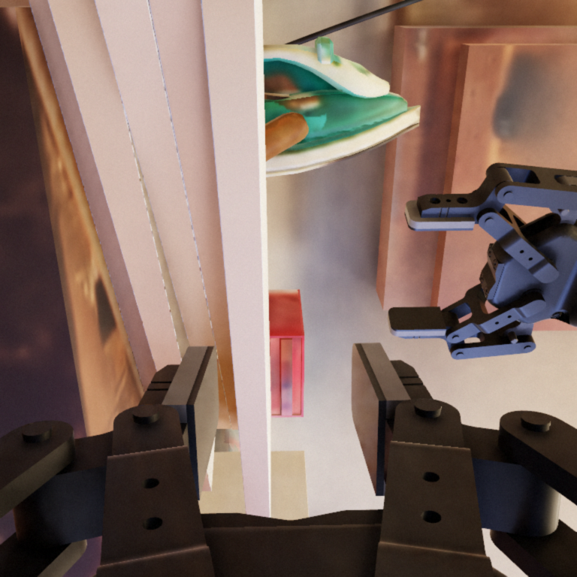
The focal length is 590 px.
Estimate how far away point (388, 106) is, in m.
0.640
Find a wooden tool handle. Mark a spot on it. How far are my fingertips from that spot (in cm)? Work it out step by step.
Where the fingertips would meet: at (285, 387), depth ≈ 15.3 cm
Wooden tool handle: at (282, 130), depth ≈ 59.9 cm
Ahead = object depth − fingertip depth = 59.9 − 15.3 = 44.6 cm
Right of the fingertips ≈ -0.6 cm
Down from the fingertips ≈ -18.5 cm
Total distance = √(ahead² + right² + down²) = √(44.6² + (-0.6)² + (-18.5)²) = 48.3 cm
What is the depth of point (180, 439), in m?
0.104
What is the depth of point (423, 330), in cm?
40.9
